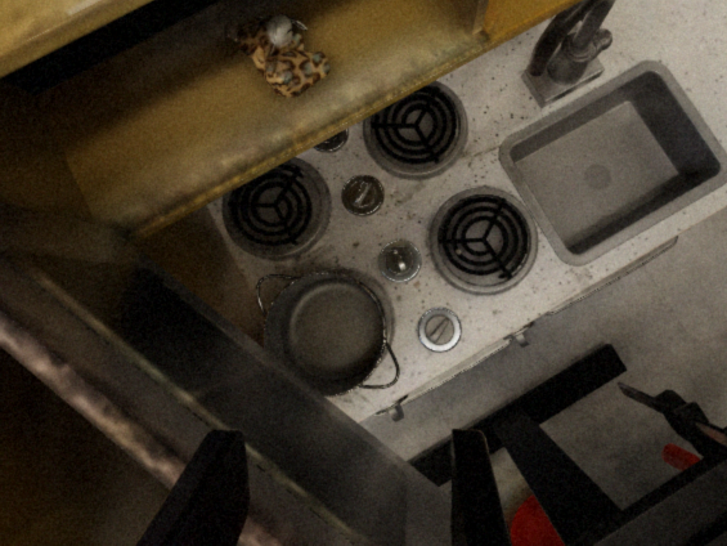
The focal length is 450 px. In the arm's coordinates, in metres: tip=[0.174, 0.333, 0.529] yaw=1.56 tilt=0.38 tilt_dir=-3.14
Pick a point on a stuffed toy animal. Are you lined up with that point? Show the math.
Stuffed toy animal: pixel (295, 68)
Going straight down, the gripper lands at: (403, 329)
Offset right in the picture ≈ -0.067 m
Offset up in the picture ≈ 0.190 m
Picture right, in the arm's axes = (cos(yaw), sin(yaw)) = (cos(1.56), sin(1.56)) = (0.011, 1.000)
Picture up, in the arm's axes = (-sin(yaw), cos(yaw)) = (-1.000, 0.011)
Move = offset right × picture right + offset up × picture up = -0.067 × (0.011, 1.000) + 0.190 × (-1.000, 0.011) = (-0.191, -0.065) m
New position = tip + move = (0.174, 0.333) + (-0.191, -0.065) = (-0.017, 0.268) m
Distance to move = √((-0.191)² + (-0.065)²) = 0.202 m
Lined up (within 0.02 m)? 0.202 ≥ 0.02, so no
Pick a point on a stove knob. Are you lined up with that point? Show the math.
Stove knob: pixel (444, 327)
Going straight down, the gripper lands at: (403, 329)
Offset right in the picture ≈ 0.048 m
Offset up in the picture ≈ 0.004 m
Picture right, in the arm's axes = (cos(yaw), sin(yaw)) = (cos(1.56), sin(1.56)) = (0.011, 1.000)
Picture up, in the arm's axes = (-sin(yaw), cos(yaw)) = (-1.000, 0.011)
Move = offset right × picture right + offset up × picture up = 0.048 × (0.011, 1.000) + 0.004 × (-1.000, 0.011) = (-0.003, 0.048) m
New position = tip + move = (0.174, 0.333) + (-0.003, 0.048) = (0.171, 0.381) m
Distance to move = √((-0.003)² + 0.048²) = 0.048 m
Lined up (within 0.02 m)? 0.048 ≥ 0.02, so no
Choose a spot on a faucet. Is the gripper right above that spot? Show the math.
Faucet: pixel (562, 19)
Going straight down, the gripper lands at: (403, 329)
Offset right in the picture ≈ 0.146 m
Offset up in the picture ≈ 0.281 m
Picture right, in the arm's axes = (cos(yaw), sin(yaw)) = (cos(1.56), sin(1.56)) = (0.011, 1.000)
Picture up, in the arm's axes = (-sin(yaw), cos(yaw)) = (-1.000, 0.011)
Move = offset right × picture right + offset up × picture up = 0.146 × (0.011, 1.000) + 0.281 × (-1.000, 0.011) = (-0.279, 0.149) m
New position = tip + move = (0.174, 0.333) + (-0.279, 0.149) = (-0.105, 0.482) m
Distance to move = √((-0.279)² + 0.149²) = 0.316 m
Lined up (within 0.02 m)? 0.316 ≥ 0.02, so no
